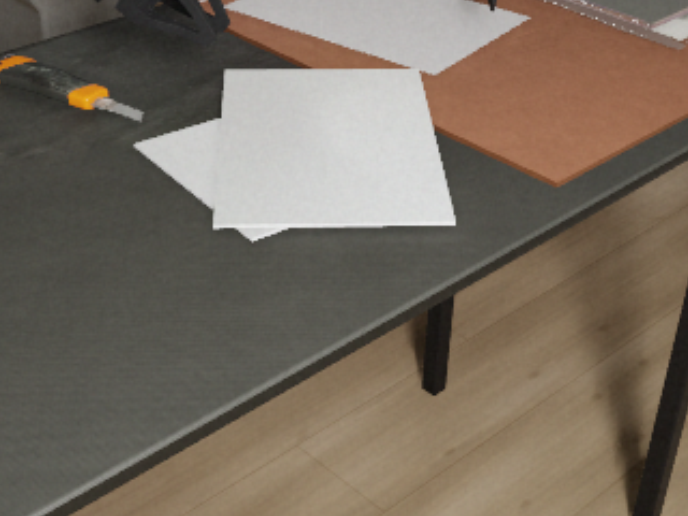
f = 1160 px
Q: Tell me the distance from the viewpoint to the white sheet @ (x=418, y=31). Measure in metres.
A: It's roughly 1.30 m from the lens.
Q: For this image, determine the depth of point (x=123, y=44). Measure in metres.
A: The depth is 1.27 m.
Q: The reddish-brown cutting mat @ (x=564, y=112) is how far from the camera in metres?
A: I'd say 1.14 m.
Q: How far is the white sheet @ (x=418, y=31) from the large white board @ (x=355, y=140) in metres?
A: It comes to 0.27 m.
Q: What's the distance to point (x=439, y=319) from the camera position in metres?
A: 1.78 m or so.
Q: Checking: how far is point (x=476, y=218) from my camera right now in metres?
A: The camera is 0.98 m from point (x=476, y=218).
